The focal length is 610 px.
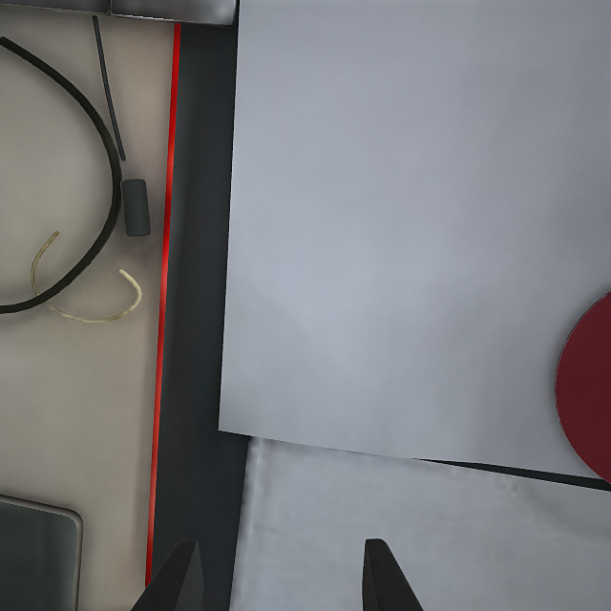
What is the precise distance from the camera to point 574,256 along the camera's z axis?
22.0 cm

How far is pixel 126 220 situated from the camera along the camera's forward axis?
238 millimetres

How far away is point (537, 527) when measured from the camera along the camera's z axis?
0.776ft

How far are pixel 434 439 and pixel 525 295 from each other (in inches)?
2.55

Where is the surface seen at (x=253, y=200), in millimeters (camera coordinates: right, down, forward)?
(-20, -41, 234)

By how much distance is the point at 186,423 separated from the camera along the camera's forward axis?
0.254 metres

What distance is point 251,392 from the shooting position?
0.799 ft

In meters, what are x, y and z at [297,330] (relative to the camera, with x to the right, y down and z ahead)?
(-0.003, 0.010, 0.237)

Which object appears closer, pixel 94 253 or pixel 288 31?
pixel 288 31

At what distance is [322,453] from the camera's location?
0.246 metres

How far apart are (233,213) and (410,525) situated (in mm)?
143

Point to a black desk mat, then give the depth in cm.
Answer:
[194, 329], 24.7 cm

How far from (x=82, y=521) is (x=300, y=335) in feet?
0.436

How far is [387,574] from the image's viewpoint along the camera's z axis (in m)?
0.092

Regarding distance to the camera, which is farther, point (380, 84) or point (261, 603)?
point (261, 603)

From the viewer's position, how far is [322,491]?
0.248 metres

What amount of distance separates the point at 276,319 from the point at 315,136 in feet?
0.234

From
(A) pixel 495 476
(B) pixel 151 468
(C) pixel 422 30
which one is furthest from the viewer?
(B) pixel 151 468

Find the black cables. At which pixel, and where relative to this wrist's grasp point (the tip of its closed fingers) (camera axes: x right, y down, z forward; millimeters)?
(27,57), offset (-106, -143, 133)
